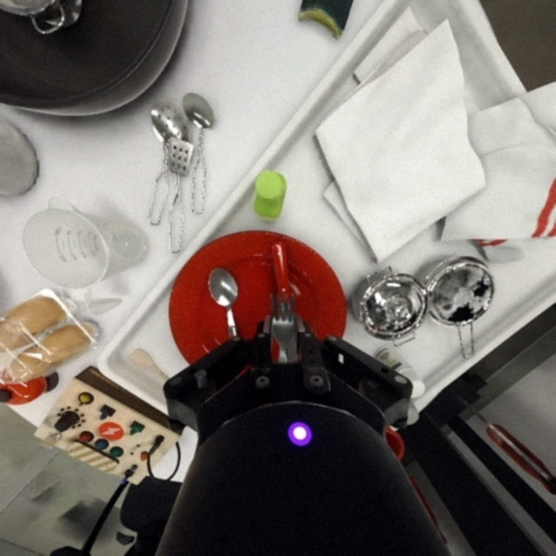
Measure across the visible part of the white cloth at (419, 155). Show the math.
Real size ~ 20.4 cm
Opposite edges: (356, 67), (456, 207)
Size in pixels = sqrt((456 - 356)**2 + (207 - 67)**2) = 172 px
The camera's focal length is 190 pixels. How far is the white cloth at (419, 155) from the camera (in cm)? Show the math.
Depth = focal length * real size / size in pixels = 190 * 20.4 / 172 = 22.5 cm
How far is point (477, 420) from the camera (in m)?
1.165
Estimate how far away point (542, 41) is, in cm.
82.1
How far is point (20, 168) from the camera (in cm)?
23.0
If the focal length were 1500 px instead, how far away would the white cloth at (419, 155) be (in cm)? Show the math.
Depth = focal length * real size / size in pixels = 1500 * 20.4 / 172 = 177.9 cm
